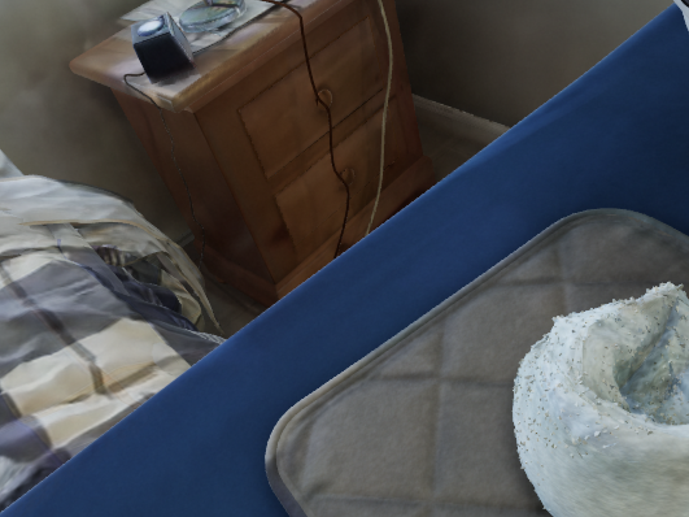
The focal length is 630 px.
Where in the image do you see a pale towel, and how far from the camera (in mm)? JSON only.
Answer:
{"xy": [671, 418], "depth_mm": 160}

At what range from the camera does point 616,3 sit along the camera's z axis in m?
1.334

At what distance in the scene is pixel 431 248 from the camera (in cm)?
32.9

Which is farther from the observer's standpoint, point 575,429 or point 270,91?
point 270,91

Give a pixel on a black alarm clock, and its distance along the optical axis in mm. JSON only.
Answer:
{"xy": [157, 63], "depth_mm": 1113}

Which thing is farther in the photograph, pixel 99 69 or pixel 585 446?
pixel 99 69

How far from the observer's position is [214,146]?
1228mm

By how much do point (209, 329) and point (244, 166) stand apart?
0.519 m

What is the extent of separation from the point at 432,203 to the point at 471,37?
1477mm

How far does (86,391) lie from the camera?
592mm

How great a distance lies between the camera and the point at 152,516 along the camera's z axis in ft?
0.846

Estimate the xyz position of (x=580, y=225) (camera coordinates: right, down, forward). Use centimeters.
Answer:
(11.4, -1.5, 30.4)

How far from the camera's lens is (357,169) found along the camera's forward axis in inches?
59.96

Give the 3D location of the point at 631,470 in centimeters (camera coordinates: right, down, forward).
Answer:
(7.1, 5.3, 15.0)

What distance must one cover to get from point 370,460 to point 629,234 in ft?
0.521

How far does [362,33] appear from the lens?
1393mm

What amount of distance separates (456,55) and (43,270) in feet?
4.433

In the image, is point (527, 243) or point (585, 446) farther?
point (527, 243)

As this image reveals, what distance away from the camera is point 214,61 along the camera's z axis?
114.9 centimetres

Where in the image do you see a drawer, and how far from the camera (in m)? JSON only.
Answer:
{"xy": [317, 204], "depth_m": 1.469}
